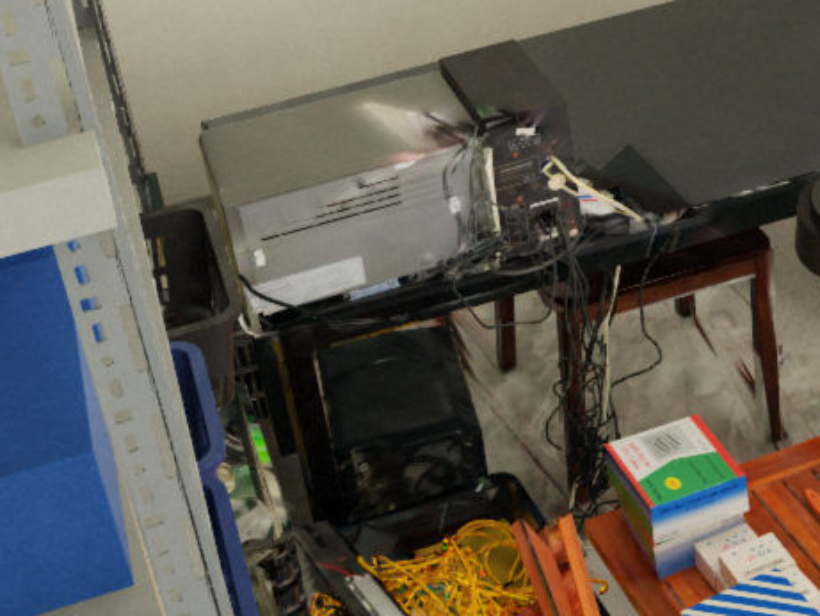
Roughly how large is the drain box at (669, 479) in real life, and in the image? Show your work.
True size ~ 15.1 cm
Endpoints: (620, 496), (733, 459)
Size in the image = sqrt((733 - 620)**2 + (496 - 459)**2) = 119 px
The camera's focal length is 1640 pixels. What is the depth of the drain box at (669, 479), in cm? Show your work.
Distance = focal length * true size / size in the image = 1640 * 15.1 / 119 = 208.1 cm
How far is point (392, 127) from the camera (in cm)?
225.1
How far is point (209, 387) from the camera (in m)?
1.754
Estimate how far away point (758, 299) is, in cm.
282.6
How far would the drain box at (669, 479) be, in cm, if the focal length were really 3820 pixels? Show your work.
Distance = focal length * true size / size in the image = 3820 * 15.1 / 119 = 484.7 cm
